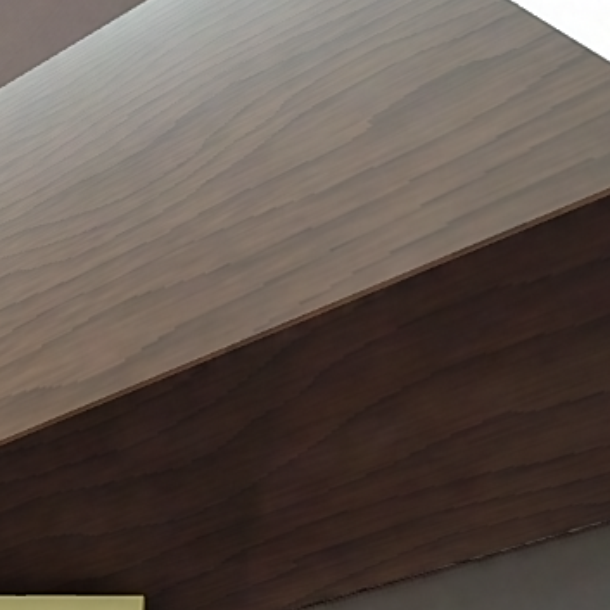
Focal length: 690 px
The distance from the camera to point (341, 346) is 5.5 cm.
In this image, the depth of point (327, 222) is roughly 6.1 cm.
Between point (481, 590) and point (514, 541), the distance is 0.9 cm.
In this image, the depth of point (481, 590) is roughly 7.9 cm.
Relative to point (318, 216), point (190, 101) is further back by 3.8 cm.
